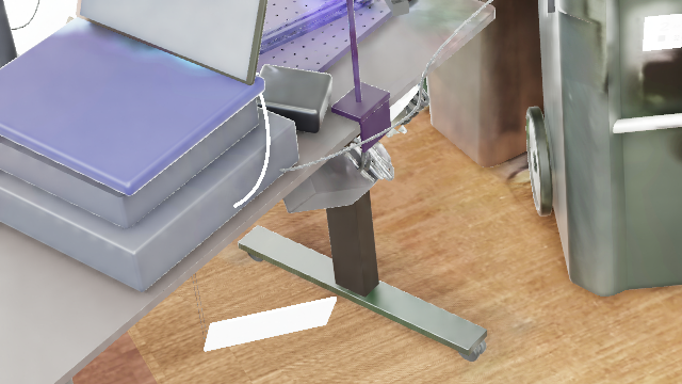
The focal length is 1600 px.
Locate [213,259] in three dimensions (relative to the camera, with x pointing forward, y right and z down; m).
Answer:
(3.516, -0.280, 0.149)

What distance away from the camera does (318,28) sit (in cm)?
273.6

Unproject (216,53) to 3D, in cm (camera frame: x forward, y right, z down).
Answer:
(237.9, -18.5, -20.5)

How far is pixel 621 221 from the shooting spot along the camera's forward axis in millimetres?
3179

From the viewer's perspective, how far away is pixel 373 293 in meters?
3.291

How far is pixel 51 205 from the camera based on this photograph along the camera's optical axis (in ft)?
7.600

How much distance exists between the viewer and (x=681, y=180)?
3.133 m

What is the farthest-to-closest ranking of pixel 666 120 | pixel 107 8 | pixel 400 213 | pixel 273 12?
pixel 400 213, pixel 666 120, pixel 273 12, pixel 107 8

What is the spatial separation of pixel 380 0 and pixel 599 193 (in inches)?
25.16

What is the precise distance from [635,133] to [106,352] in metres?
1.168

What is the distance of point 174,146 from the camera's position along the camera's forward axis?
225.3 cm

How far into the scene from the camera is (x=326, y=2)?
2752 millimetres

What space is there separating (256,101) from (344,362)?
3.178 feet

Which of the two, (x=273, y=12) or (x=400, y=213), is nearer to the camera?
(x=273, y=12)

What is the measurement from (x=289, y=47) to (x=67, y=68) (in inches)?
16.92

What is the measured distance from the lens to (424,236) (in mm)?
3514

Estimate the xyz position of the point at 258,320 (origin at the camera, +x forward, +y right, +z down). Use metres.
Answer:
(2.744, -0.142, 0.220)

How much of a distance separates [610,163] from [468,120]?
2.062 ft

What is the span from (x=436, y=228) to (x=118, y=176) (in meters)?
1.423

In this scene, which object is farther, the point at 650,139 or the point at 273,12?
the point at 650,139

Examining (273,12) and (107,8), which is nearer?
(107,8)

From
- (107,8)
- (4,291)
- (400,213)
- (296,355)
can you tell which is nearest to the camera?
(4,291)

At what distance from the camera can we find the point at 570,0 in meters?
2.824
